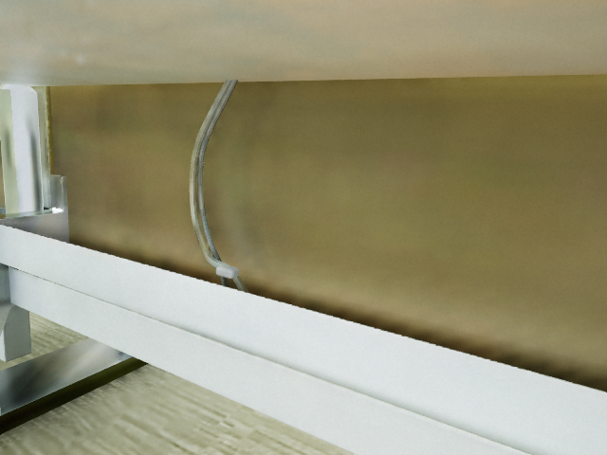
### Tell me the distance from the camera to point 576,224.
49.0 cm

### What's the camera's distance to point 197,20?
31.5 cm

### Tell me the distance from the camera to point 290,111.
65.8 cm

### which is nearer, point 528,181 or point 275,96
point 528,181

### Let me check the distance from point 576,224 to point 528,181.
6.7 cm

### how far away is point 237,282 from the camera in this shot
65.7 cm

### From the camera, how far is point 488,433?
40.8 cm

